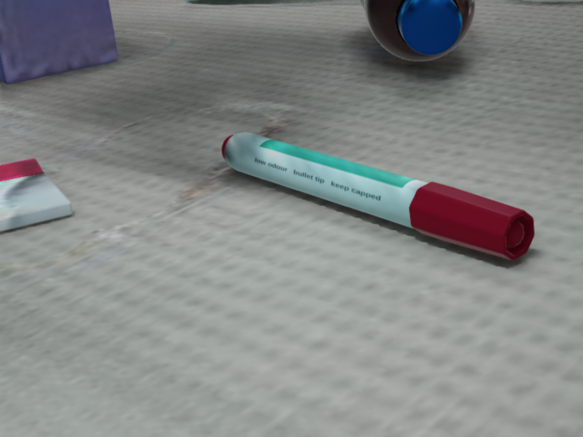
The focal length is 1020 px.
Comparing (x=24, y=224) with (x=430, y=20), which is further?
(x=430, y=20)

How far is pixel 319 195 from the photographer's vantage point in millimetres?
353

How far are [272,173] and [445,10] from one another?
156 mm

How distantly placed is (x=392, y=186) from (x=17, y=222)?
5.27 inches

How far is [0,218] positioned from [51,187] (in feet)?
0.103

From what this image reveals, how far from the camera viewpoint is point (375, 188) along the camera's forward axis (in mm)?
329

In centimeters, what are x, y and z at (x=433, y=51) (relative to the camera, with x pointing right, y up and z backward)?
(6.7, 7.9, -48.4)

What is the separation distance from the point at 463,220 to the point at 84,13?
348 millimetres

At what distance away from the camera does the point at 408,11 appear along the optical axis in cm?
47.7

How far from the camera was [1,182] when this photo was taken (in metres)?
0.394

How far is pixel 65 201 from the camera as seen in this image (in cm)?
36.7

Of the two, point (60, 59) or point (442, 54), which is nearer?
point (442, 54)

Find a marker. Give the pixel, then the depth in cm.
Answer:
(356, 182), 33.6 cm

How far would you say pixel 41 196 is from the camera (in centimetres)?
37.4

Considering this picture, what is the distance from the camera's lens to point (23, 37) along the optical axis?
1.861ft

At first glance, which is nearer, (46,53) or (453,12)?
(453,12)

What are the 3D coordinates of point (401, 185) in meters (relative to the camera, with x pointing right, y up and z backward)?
(0.035, 0.010, -0.323)

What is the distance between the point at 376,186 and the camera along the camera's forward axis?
329mm
